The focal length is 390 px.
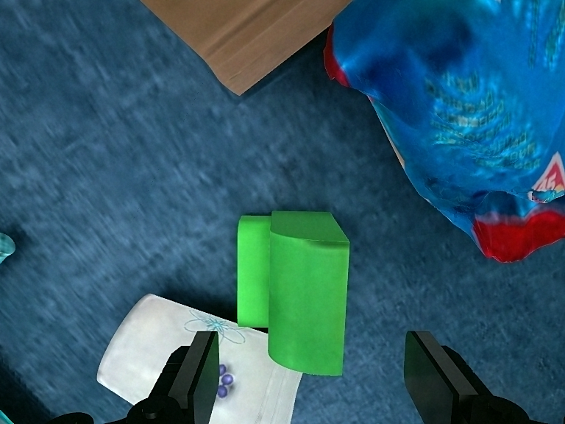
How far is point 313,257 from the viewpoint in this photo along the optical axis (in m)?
0.165

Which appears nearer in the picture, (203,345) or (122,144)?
(203,345)

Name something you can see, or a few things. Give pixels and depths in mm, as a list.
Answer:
- green block [273, 283]: 179 mm

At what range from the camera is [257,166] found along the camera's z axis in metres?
0.221

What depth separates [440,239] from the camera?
9.05 inches

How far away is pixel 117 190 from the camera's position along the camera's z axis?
0.731 feet

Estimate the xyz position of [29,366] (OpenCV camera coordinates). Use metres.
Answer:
(-0.160, 0.098, 0.244)

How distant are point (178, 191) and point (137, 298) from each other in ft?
0.236

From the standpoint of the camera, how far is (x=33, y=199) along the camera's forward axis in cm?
22.3

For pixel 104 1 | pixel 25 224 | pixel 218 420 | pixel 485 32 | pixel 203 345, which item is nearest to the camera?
pixel 203 345

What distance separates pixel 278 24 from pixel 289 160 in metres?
0.093

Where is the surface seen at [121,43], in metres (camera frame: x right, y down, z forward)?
(-0.087, -0.090, 0.207)

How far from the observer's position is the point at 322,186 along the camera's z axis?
223mm

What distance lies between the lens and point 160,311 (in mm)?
201

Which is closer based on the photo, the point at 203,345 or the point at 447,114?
the point at 203,345

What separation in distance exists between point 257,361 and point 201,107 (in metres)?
0.138

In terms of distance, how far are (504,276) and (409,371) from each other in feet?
0.449

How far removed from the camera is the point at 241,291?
20.4 cm
